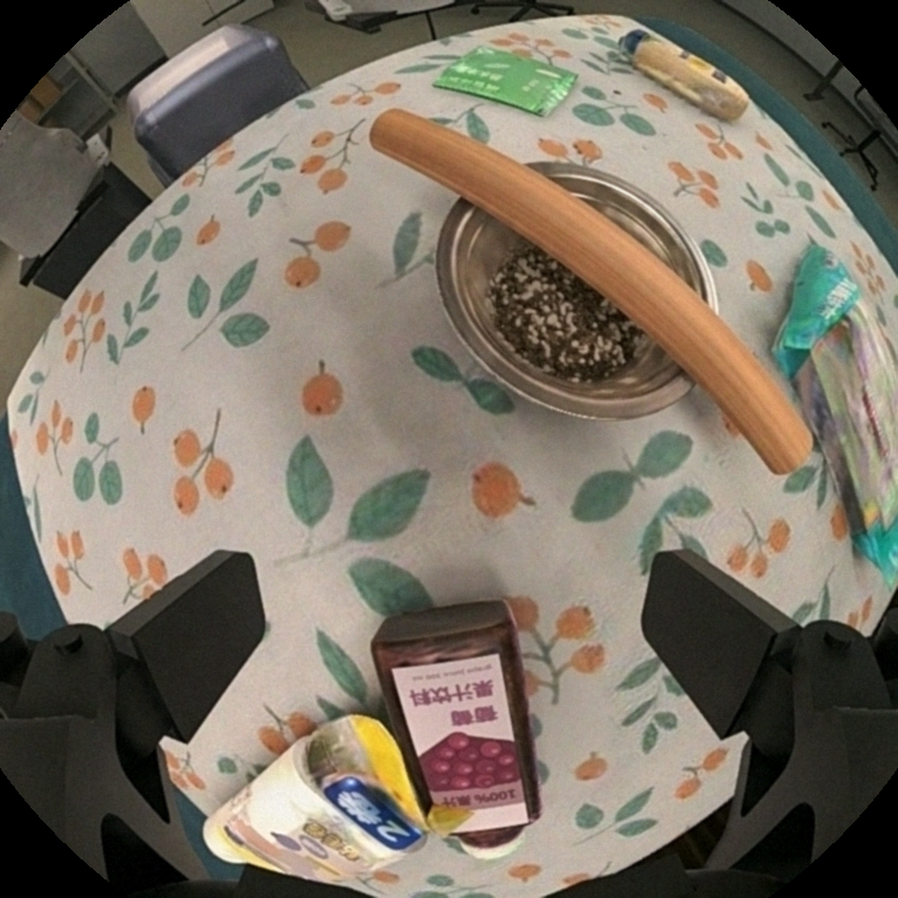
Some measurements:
Which is closer to the gripper's jaws: the point at (76, 487), or the cream mayonnaise bottle located at (664, 78)? Answer in a sentence. Go with the point at (76, 487).
From the fingertips, how far forward (along the gripper axis) is the point at (675, 705)? Answer in a sentence. It's 0.068 metres.
teleop check: sideways distance from claw to the dark purple juice bottle located at (432, 663)? Tell me briefly. About 0.008 metres left, I think.
How far should the hand move laterally to line up with the wooden rolling pin located at (428, 139)? Tell me briefly. 0.010 metres left.
I want to know the distance between the gripper fingertips and the white garbage bag rolls located at (329, 807). Answer in a sentence. That's about 0.167 metres.
What move do the gripper fingers need, in their own frame, to reach the steel bowl located at (467, 288)? Reply in plain English. To get to the steel bowl located at (467, 288): 0.007 metres right, 0.089 metres up and 0.088 metres forward.
